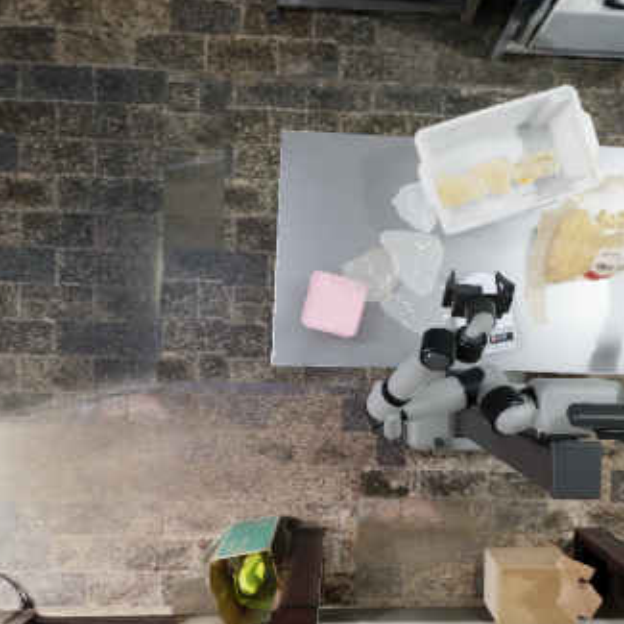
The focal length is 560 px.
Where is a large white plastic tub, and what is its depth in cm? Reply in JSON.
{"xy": [567, 135], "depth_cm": 151.5}
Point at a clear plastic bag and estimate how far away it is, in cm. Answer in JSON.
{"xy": [413, 250], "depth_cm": 153.2}
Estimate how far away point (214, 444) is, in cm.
240.6
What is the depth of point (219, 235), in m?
2.389
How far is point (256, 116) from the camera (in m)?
2.387
